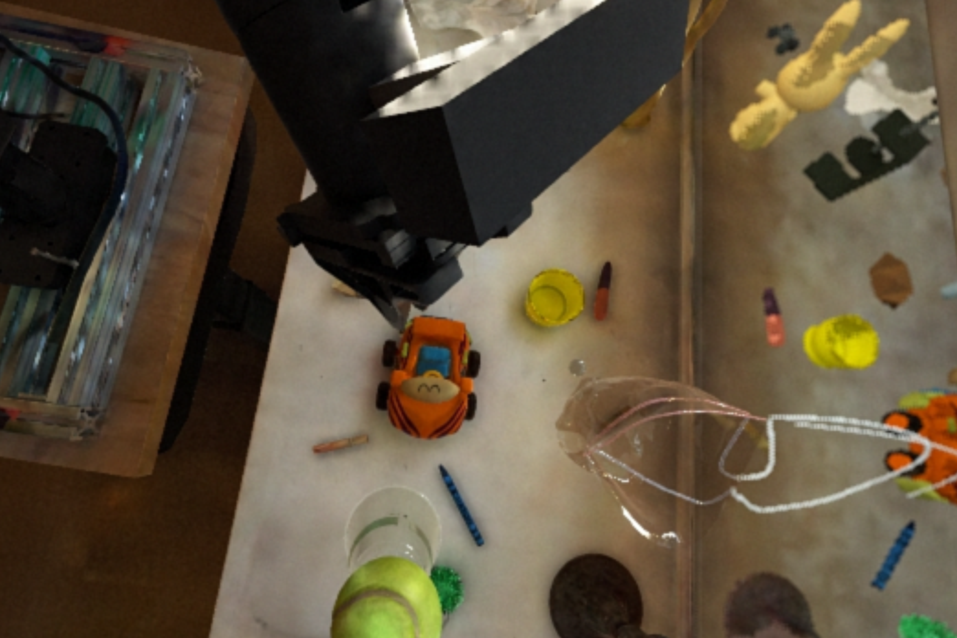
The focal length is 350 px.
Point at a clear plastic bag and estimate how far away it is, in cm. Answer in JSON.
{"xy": [627, 450], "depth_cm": 37.9}
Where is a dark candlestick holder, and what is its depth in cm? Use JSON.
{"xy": [582, 589], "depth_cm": 34.1}
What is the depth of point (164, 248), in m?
0.461
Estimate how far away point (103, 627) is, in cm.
105.4
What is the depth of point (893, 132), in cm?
24.2
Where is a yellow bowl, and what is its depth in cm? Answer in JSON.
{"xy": [545, 301], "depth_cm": 39.4}
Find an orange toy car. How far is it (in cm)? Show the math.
Pixel: (437, 404)
Endpoints: (422, 439), (433, 317)
Apparent span = √((433 - 422)² + (439 - 317)²) = 122 px
Real span ≈ 11.2 cm
Distance from the camera = focal length · real span / apparent span = 350 · 11.2 / 122 = 32.1 cm
